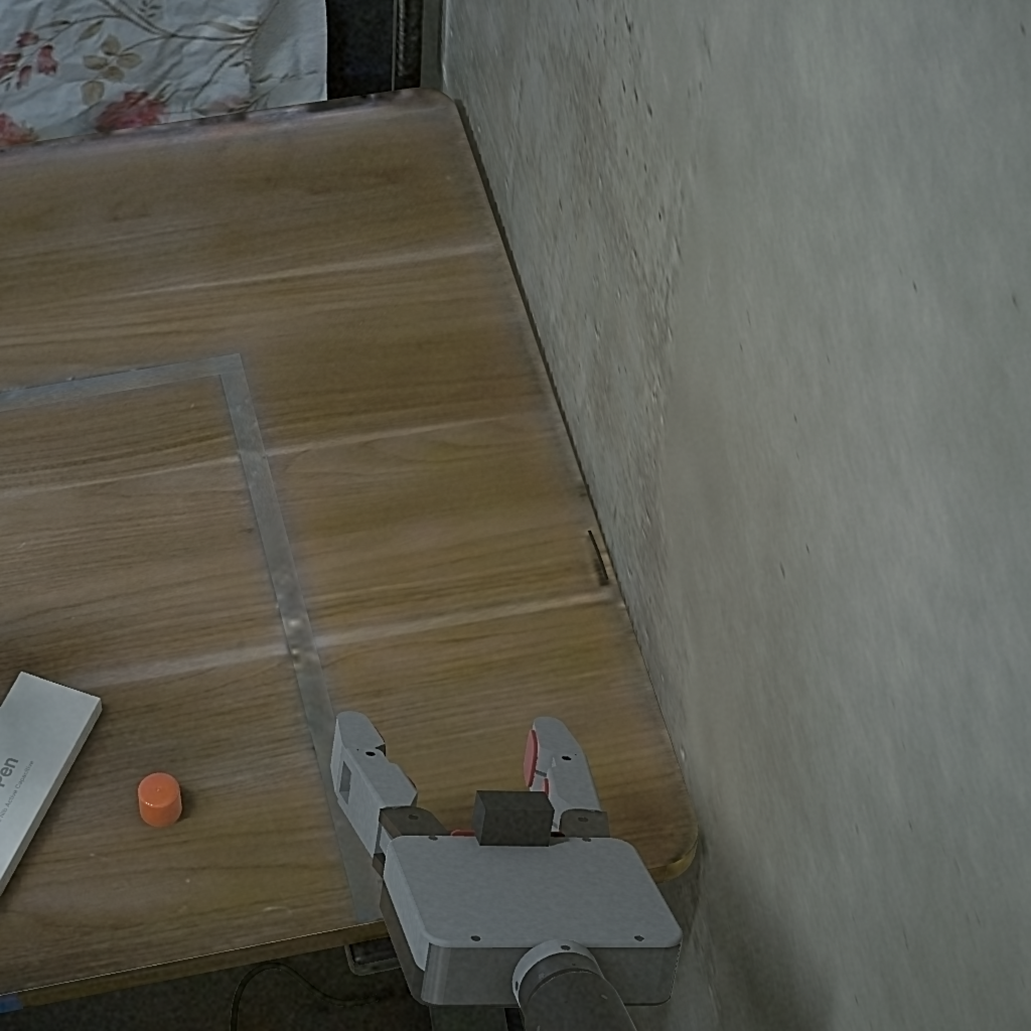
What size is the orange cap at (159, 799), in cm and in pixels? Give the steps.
True size ≈ 3.5 cm
Opposite edges: (156, 773), (163, 826)
Apparent size = sqrt((163 - 156)^2 + (826 - 773)^2) = 53 px
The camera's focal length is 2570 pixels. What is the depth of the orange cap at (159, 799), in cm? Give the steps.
Depth = focal length * true size / apparent size = 2570 * 3.5 / 53 = 169.7 cm
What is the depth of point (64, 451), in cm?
186.5
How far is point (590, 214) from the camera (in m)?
1.742
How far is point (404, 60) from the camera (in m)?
2.152
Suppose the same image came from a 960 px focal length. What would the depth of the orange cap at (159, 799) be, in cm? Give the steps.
Depth = focal length * true size / apparent size = 960 * 3.5 / 53 = 63.4 cm
